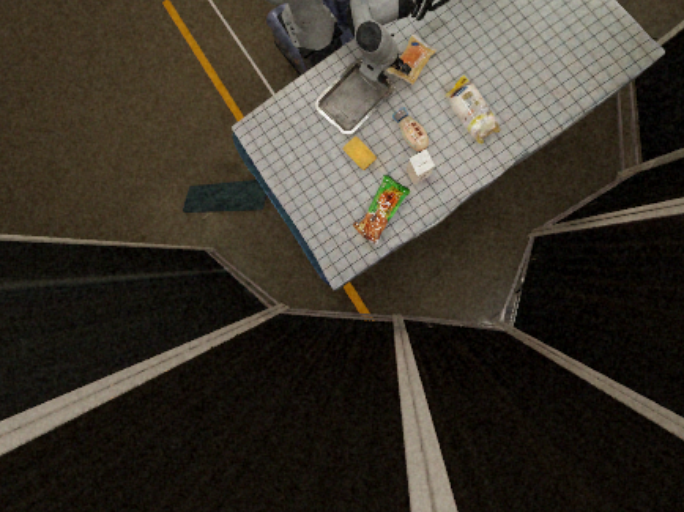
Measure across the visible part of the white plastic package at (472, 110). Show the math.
True size ≈ 21.1 cm
Edge pixels: (455, 85), (489, 135)
Size in pixels = √((489 − 455)² + (135 − 85)²) = 60 px
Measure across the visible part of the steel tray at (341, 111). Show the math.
True size ≈ 18.4 cm
Edge pixels: (336, 78), (371, 113)
Size in pixels = √((371 − 336)² + (113 − 78)²) = 49 px
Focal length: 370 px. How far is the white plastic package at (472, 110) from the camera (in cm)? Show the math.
Depth = focal length × true size / size in pixels = 370 × 21.1 / 60 = 130.1 cm
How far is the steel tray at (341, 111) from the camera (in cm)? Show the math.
Depth = focal length × true size / size in pixels = 370 × 18.4 / 49 = 138.9 cm
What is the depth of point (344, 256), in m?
1.279
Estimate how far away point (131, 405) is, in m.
0.685
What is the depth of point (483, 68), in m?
1.310
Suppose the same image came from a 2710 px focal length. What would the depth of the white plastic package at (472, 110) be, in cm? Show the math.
Depth = focal length × true size / size in pixels = 2710 × 21.1 / 60 = 953.0 cm
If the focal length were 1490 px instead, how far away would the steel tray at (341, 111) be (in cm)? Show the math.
Depth = focal length × true size / size in pixels = 1490 × 18.4 / 49 = 559.5 cm
